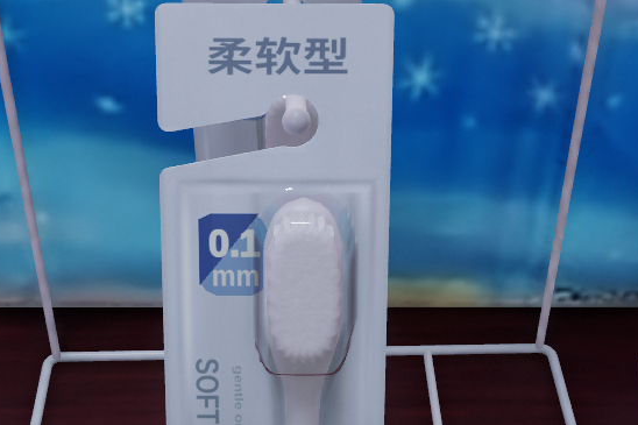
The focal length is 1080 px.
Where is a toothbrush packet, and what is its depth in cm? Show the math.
Location: (316, 374)
Edges: (161, 270), (387, 270)
Size in pixels = 387 - 161 = 226 px
Actual size ≈ 4.0 cm
Depth = focal length × actual size / size in pixels = 1080 × 4.0 / 226 = 19.1 cm
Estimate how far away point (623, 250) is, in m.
0.535
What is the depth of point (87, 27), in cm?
44.1
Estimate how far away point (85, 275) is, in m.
0.551
